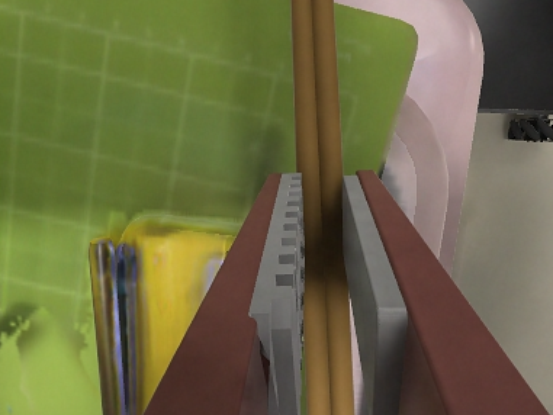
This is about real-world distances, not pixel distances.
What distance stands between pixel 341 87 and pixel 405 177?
3.5cm

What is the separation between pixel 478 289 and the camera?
114.6 centimetres

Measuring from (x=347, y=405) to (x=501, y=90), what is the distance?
0.876m

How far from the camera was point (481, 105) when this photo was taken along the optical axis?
0.725 meters

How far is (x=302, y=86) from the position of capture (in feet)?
0.216

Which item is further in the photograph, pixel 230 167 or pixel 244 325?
pixel 230 167

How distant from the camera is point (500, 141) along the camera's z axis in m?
1.015

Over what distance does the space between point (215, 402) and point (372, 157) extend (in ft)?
0.284

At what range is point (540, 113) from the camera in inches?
33.97

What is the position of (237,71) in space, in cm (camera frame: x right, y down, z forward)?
(-1.1, -4.1, 9.8)

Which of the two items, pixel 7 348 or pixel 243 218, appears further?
pixel 7 348

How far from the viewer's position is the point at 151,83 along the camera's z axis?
102 millimetres

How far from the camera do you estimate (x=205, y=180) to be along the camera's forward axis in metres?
0.108

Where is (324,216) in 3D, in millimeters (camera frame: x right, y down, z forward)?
(11, 2, 72)

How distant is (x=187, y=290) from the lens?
0.361 feet

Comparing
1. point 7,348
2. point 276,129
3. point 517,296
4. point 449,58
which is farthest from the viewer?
point 517,296

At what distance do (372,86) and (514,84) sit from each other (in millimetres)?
848
